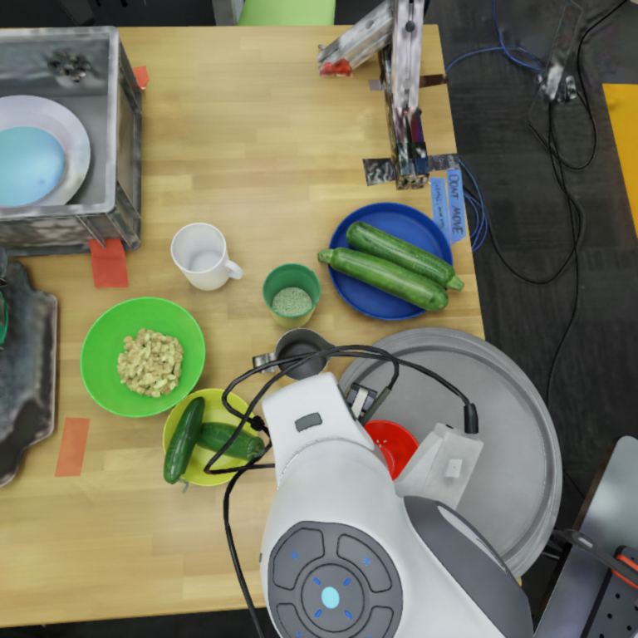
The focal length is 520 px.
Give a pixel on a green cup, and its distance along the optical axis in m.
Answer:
(287, 271), 0.712 m

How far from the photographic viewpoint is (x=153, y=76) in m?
0.869

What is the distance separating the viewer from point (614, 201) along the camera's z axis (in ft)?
5.577

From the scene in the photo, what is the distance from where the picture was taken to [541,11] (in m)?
1.904

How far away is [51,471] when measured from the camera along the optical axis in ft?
2.276

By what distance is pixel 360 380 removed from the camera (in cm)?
73.7

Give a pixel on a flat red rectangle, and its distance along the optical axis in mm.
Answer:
[112,258], 775 mm

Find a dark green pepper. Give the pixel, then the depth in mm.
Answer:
[180,460], 635 mm

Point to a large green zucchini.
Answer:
[373, 266]

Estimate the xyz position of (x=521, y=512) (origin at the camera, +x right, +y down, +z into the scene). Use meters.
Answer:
(0.270, 0.259, 0.699)

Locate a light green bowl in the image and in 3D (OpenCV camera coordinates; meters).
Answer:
(131, 318), at (-0.256, -0.001, 0.716)

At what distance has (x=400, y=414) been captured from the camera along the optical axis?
728 mm

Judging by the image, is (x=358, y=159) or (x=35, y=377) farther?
(x=358, y=159)

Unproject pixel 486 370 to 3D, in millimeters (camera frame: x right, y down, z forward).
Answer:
(240, 73, 750)

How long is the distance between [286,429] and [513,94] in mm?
1780

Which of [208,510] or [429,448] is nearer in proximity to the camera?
[429,448]

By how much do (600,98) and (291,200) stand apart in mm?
1534

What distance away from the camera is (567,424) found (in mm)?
1496

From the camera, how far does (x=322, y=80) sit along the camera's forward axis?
2.887ft

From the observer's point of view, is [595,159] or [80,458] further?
[595,159]

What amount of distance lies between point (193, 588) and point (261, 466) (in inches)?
11.80

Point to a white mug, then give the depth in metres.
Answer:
[199,248], 0.769 metres

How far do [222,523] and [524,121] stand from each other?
1.654 meters
